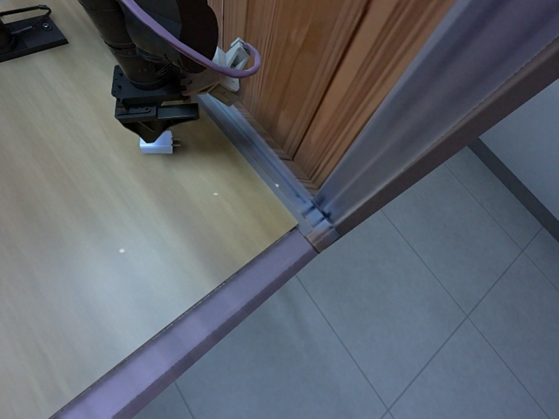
Judging from the image, how far is the spot at column 515, row 311 from the spot at column 365, row 73?
A: 166.8 centimetres
B: 544.1 centimetres
C: 301.2 centimetres
Answer:
A
From the camera, how far is the spot at column 273, row 404?
A: 149.9 centimetres
B: 99.3 centimetres
Answer:
B
Depth of the spot at column 227, row 345 from the viewer?
A: 103.3 centimetres
B: 22.9 centimetres
C: 48.6 centimetres
D: 219.4 centimetres
Answer:
A
Of the spot at column 365, row 73 and the spot at column 412, row 82, which is a longer way from the camera?
A: the spot at column 365, row 73
B: the spot at column 412, row 82
Answer:
A
